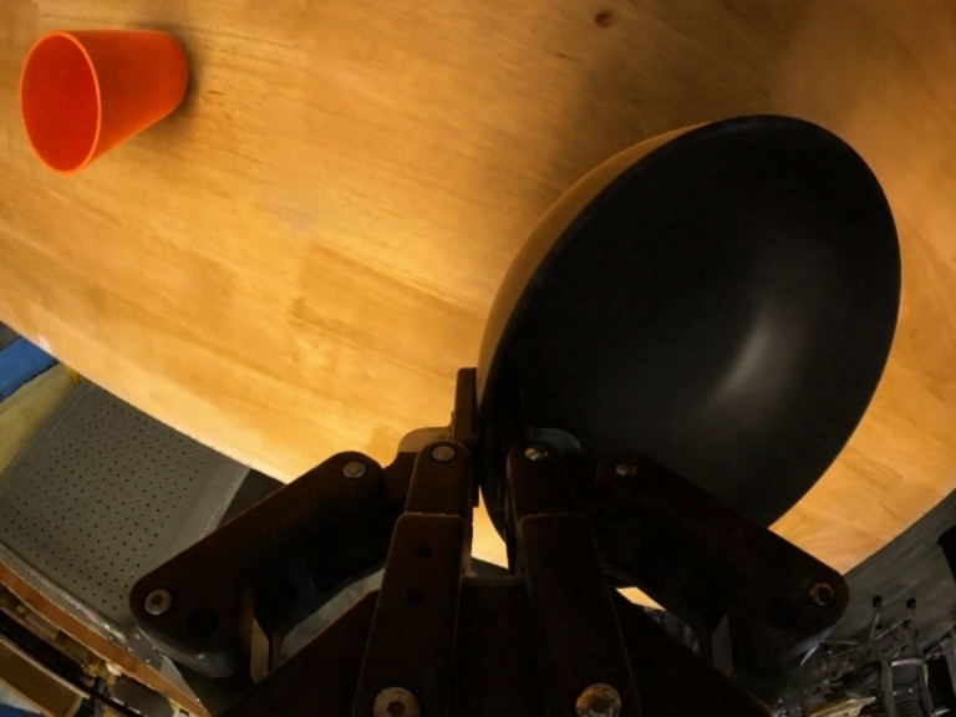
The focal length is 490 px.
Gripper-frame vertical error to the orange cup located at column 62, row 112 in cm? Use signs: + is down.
-11.8
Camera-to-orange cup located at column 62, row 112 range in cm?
18.2
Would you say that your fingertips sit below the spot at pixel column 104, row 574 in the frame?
no
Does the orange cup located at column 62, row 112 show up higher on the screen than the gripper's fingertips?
yes
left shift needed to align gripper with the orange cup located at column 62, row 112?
yes
